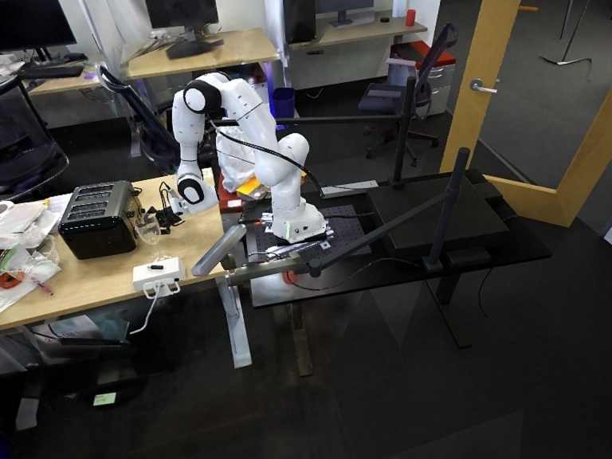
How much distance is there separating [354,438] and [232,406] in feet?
1.950

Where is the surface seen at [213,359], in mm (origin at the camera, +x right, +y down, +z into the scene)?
(-493, 692, 1989)

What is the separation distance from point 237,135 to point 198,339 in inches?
45.20

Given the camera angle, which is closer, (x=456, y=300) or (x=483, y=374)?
(x=483, y=374)

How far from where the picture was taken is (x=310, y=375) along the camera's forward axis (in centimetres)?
188.4

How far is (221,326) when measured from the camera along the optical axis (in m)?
2.133

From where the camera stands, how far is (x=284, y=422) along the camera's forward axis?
5.735ft

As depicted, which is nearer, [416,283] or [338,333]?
[338,333]

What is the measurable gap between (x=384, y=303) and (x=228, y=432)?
42.21 inches

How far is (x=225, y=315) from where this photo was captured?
218.2 centimetres

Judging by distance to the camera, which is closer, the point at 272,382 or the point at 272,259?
the point at 272,259

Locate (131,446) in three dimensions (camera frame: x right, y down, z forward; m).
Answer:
(-0.791, 0.987, 1.701)

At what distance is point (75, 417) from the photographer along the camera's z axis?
1796 mm

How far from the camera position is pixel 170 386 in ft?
6.218

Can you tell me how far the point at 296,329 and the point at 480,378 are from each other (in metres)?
0.962

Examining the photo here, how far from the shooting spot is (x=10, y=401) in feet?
6.144

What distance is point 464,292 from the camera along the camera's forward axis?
2231mm

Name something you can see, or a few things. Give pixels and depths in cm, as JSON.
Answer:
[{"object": "wine glass", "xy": [143, 224], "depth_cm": 142.1}, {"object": "white power outlet box", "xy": [154, 278], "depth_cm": 138.2}]
